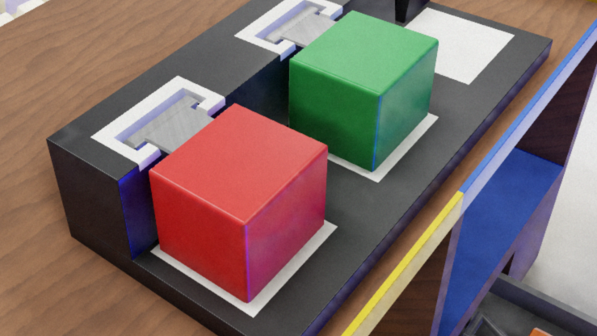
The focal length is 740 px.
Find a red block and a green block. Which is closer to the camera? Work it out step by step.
Red block: pixel (225, 216), depth ≈ 12.6 cm
Green block: pixel (367, 74), depth ≈ 15.4 cm
Comparison: 12.6 < 15.4
Closer: red block
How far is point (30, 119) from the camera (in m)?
0.194
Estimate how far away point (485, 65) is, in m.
0.192
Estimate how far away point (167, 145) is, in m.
0.140
